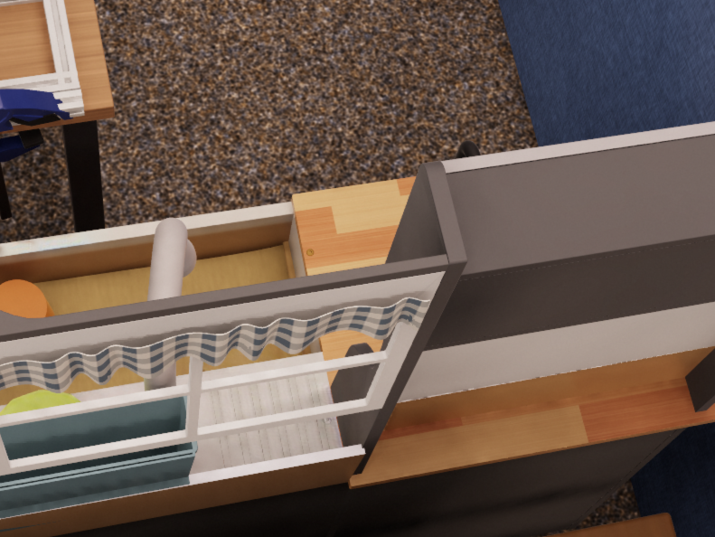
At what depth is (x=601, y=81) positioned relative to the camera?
185.9cm

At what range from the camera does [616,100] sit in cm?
182.2

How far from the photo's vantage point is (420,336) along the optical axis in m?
1.07

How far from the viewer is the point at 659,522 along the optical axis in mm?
1211

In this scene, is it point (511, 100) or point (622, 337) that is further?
point (511, 100)

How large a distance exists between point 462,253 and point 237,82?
1253 mm

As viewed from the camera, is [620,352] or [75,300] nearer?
[620,352]

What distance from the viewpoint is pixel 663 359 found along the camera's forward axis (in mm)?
1419

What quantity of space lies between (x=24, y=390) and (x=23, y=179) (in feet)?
2.00

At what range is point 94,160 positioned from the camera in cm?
171.0

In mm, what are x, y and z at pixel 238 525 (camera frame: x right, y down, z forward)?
(-115, 248, 1528)

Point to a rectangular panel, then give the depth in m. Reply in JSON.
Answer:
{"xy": [465, 162], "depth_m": 1.008}

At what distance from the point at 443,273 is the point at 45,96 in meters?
0.67

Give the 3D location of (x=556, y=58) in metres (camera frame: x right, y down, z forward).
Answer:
(0.254, -0.268, 2.006)

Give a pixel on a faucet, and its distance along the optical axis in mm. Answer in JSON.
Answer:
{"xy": [171, 258], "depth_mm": 1223}

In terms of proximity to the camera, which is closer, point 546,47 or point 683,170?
point 683,170

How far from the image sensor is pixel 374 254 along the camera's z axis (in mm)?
1512

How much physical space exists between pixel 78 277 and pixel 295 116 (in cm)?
65.0

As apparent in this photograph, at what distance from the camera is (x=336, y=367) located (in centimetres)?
109.9
